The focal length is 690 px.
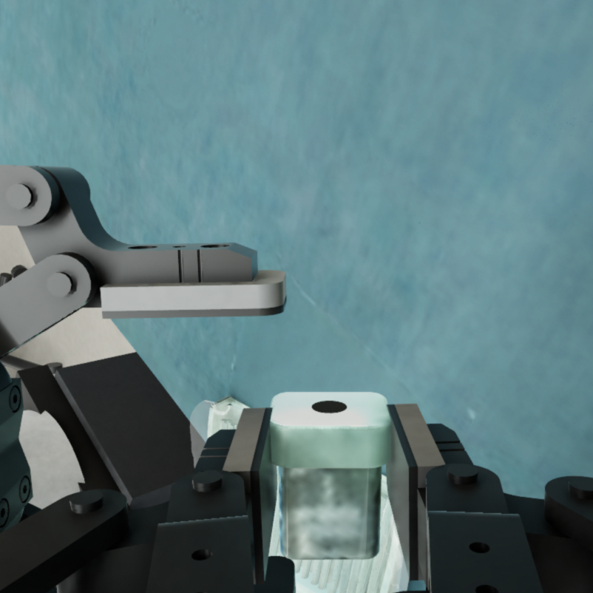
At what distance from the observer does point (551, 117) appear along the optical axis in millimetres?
248

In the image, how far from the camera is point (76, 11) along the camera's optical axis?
0.486m

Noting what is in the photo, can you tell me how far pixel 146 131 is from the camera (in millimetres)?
443

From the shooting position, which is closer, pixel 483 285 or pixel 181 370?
pixel 483 285

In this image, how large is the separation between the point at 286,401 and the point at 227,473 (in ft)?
0.135

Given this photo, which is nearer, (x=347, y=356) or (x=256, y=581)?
(x=256, y=581)

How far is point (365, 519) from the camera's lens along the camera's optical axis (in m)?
0.149

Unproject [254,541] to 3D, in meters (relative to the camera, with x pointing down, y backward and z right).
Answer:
(0.044, -0.125, -0.007)

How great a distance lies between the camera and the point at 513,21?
0.254 m

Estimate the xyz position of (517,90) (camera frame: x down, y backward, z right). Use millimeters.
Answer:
(-77, -256, 82)

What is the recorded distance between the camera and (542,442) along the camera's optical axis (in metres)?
0.268

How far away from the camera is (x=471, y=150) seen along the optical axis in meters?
0.274

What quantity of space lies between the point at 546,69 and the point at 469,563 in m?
0.213

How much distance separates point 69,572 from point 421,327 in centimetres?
22.5

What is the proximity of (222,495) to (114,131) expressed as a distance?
15.82 inches

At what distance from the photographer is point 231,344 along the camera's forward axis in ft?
1.337

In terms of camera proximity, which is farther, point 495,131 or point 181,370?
point 181,370
